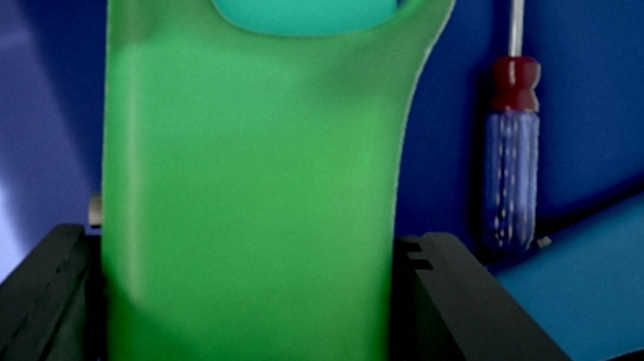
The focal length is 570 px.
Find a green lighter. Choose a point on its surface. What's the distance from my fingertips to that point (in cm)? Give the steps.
Where the fingertips would meet: at (253, 289), depth ≈ 6.9 cm
Green lighter: at (192, 260), depth ≈ 6.0 cm
Ahead = object depth - fingertip depth = 6.0 - 6.9 = -0.9 cm
Right of the fingertips ≈ -0.7 cm
Down from the fingertips ≈ -0.6 cm
Total distance = sqrt(ahead^2 + right^2 + down^2) = sqrt((-0.9)^2 + (-0.7)^2 + (-0.6)^2) = 1.3 cm
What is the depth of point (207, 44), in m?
0.064
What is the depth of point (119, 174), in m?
0.062
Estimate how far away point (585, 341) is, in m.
0.149
